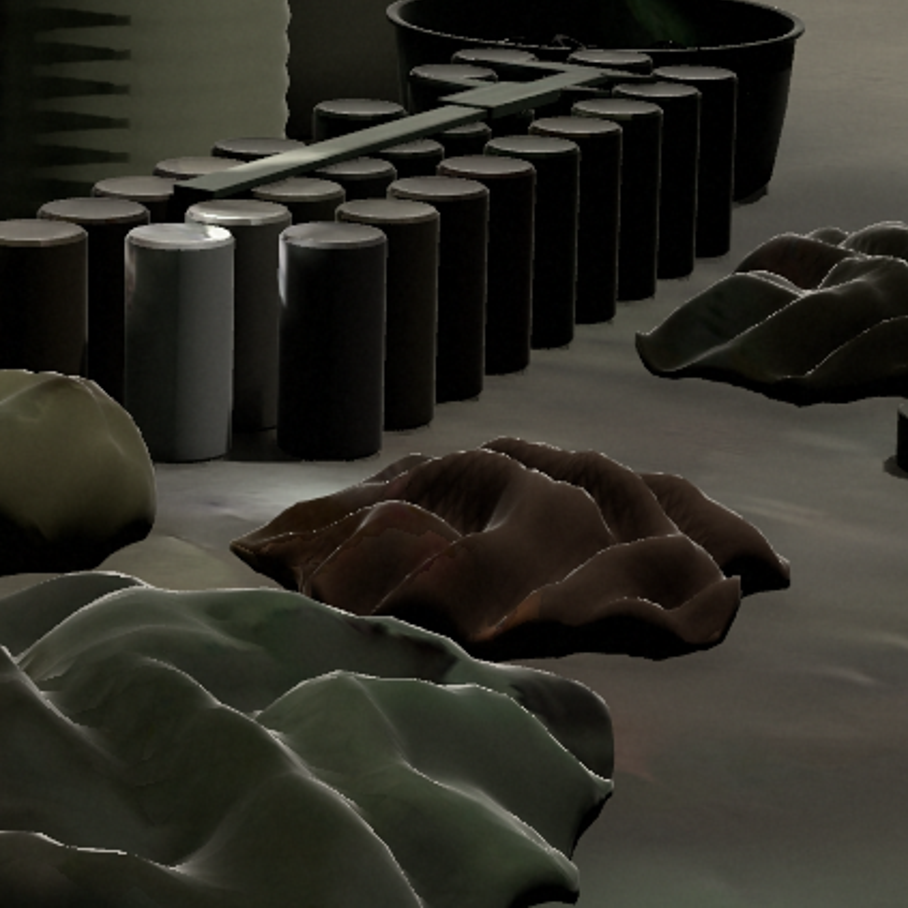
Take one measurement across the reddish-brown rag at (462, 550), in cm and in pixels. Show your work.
True size ≈ 18.3 cm
Edges: (234, 554), (770, 546)
Size in pixels = √((770 - 234)² + (554 - 546)²) = 536 px
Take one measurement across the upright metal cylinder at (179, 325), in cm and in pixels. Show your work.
True size ≈ 9.1 cm
Edges: (179, 223), (179, 463)
Size in pixels = 463 - 223 = 240 px
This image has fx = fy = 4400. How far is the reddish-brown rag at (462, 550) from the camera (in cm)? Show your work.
Depth = focal length × true size / size in pixels = 4400 × 18.3 / 536 = 150.2 cm
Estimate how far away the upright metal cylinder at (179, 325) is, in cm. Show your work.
Depth = focal length × true size / size in pixels = 4400 × 9.1 / 240 = 166.8 cm
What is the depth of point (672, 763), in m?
1.347
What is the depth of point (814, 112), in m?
2.462
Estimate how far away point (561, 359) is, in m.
1.859
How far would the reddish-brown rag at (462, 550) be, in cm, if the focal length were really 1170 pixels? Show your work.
Depth = focal length × true size / size in pixels = 1170 × 18.3 / 536 = 39.9 cm
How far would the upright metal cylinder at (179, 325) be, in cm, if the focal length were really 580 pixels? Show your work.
Depth = focal length × true size / size in pixels = 580 × 9.1 / 240 = 22.0 cm
